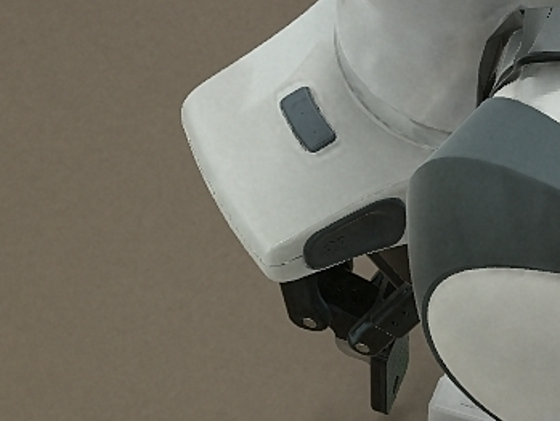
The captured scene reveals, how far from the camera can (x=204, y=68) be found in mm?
1246

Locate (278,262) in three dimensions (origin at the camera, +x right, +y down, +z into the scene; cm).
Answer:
(0.0, 1.5, 94.9)

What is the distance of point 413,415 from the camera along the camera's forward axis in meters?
1.16

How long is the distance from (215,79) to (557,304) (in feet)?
0.67

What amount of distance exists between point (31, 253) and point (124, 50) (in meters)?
0.09

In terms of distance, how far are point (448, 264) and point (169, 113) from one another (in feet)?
1.41

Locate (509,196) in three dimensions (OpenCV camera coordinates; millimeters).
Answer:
(54, -3, 802)

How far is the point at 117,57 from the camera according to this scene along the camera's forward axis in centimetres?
125.0

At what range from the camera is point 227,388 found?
1.17m

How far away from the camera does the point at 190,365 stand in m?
1.17

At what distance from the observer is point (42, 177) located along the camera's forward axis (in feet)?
4.01

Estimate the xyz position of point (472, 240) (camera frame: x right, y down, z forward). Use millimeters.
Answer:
(46, 7, 810)

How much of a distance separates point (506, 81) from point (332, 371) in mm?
342

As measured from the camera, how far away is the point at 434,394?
112.1cm

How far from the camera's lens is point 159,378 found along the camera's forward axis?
1.17 m

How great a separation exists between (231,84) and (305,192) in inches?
1.75

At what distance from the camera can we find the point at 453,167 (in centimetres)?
81.8
